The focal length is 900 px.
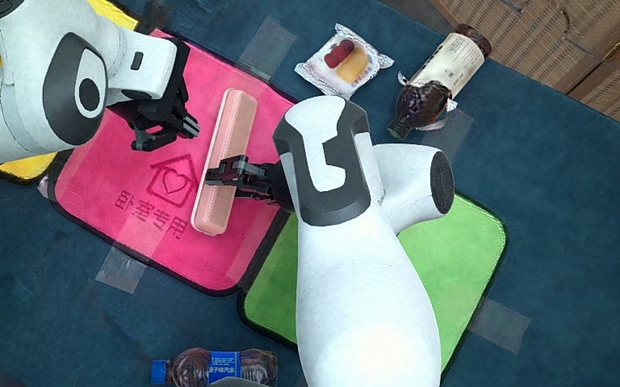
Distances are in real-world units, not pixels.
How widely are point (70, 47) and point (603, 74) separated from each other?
4.122 feet

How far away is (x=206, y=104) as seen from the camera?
4.090 feet

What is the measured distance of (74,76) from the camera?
85.9cm

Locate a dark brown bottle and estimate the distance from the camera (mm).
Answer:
(451, 52), 1244 mm

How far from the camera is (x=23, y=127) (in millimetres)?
860

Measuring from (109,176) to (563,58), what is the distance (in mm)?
1063

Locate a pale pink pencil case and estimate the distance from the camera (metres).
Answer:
[232,113], 1.195 metres

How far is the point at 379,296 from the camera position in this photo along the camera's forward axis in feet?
2.117

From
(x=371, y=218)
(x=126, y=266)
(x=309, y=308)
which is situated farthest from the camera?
(x=126, y=266)

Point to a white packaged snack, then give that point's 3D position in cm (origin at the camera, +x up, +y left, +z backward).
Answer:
(345, 60), at (18.8, -4.9, -126.0)

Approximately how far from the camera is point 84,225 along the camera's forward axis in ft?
3.901

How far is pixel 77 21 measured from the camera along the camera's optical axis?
89.7 cm

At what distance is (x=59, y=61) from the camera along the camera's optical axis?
2.823 feet

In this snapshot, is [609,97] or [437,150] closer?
[437,150]

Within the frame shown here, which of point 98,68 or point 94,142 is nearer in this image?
point 98,68

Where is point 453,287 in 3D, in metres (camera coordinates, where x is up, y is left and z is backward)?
(-0.129, -0.196, -1.228)

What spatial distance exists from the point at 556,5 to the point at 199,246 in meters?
0.951

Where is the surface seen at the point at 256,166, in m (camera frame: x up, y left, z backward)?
(0.033, 0.066, -1.101)

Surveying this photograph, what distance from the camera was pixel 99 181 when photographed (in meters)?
1.205

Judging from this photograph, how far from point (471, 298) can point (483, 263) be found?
2.10 inches
